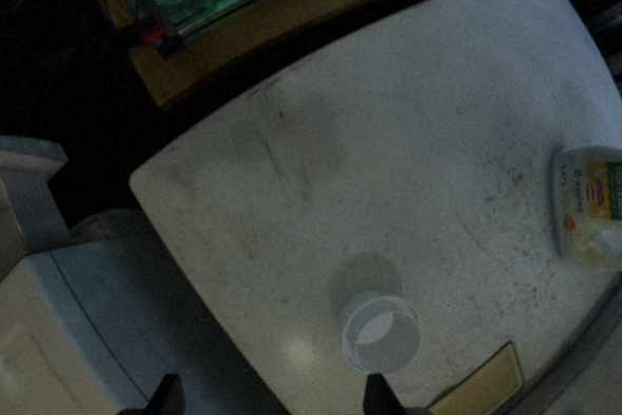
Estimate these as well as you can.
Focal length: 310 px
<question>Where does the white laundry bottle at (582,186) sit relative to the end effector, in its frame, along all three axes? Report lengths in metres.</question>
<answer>0.346 meters to the right, 0.119 meters up and 0.091 meters forward in the gripper frame.</answer>
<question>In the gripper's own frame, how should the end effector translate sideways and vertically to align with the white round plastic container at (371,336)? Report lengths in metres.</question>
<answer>The in-plane displacement from the gripper axis to the white round plastic container at (371,336) amounts to 0.100 meters to the right and 0.044 meters down.</answer>
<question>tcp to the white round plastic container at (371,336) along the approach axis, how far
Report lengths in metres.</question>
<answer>About 0.143 meters along the axis.</answer>
